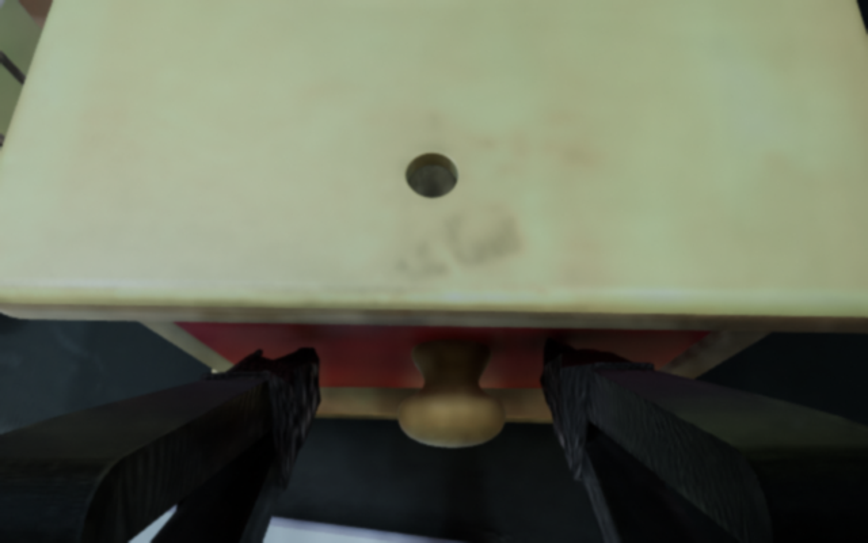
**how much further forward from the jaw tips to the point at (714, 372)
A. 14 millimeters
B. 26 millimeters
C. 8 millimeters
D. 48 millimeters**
D

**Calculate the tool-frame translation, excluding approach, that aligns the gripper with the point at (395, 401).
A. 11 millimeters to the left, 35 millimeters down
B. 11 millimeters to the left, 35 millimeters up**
A

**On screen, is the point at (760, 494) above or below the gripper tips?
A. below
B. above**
A

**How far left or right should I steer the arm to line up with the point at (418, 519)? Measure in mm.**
4 millimeters to the left

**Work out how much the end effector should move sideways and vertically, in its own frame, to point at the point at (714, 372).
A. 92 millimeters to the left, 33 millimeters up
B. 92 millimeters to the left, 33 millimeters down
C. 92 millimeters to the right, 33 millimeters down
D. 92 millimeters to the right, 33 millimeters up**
C

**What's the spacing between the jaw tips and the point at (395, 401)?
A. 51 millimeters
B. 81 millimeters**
A

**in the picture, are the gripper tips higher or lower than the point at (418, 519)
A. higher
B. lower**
A

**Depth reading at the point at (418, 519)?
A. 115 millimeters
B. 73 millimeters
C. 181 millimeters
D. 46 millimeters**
C

